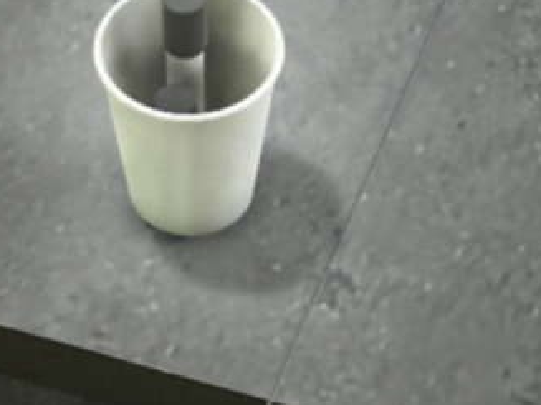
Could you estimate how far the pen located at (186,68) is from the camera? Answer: It's roughly 4.1 ft from the lens.
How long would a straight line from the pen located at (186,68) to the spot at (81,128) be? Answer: My estimate is 0.3 ft.
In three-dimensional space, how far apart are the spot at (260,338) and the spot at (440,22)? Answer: Looks like 0.7 ft.
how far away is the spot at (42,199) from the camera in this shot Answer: Estimated at 4.2 ft.
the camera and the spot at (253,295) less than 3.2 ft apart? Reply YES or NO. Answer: NO
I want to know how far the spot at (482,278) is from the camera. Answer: Approximately 4.2 ft.
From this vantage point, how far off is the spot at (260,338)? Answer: Depth: 4.1 ft.
